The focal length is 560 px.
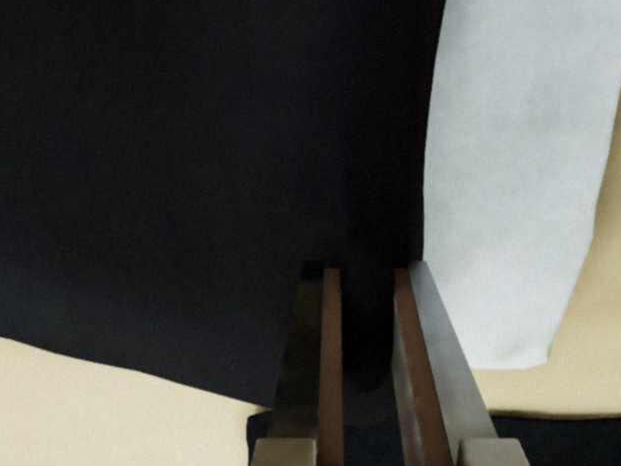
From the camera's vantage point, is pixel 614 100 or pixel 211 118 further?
pixel 614 100

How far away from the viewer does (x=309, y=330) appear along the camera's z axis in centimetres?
8.3

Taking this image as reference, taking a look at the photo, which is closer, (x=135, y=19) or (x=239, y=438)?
(x=135, y=19)

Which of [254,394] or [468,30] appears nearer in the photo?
[468,30]

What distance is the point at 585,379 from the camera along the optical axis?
0.763ft

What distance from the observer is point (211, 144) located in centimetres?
11.8

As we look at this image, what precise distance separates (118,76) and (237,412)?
17.6 cm

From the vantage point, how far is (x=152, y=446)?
27.2 cm

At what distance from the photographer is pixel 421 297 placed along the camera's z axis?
0.091 metres

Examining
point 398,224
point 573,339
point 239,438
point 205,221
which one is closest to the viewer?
point 398,224

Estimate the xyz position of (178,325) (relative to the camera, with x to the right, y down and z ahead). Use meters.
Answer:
(-0.036, 0.025, 0.153)

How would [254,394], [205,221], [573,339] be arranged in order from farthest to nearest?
[573,339], [254,394], [205,221]

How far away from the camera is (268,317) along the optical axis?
0.131 metres

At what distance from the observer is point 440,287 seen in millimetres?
170

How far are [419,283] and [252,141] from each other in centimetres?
4.3

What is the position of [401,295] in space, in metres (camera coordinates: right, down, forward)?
(0.015, 0.010, 0.093)

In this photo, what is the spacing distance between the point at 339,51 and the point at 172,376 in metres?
0.112

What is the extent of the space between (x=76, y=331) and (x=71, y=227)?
0.042 meters

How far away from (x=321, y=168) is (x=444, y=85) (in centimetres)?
5.6

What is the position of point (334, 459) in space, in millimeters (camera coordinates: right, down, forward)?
(3, 25, 62)

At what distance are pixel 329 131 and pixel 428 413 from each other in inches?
2.08

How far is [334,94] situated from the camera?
0.099 m

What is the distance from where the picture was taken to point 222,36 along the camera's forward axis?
0.106m
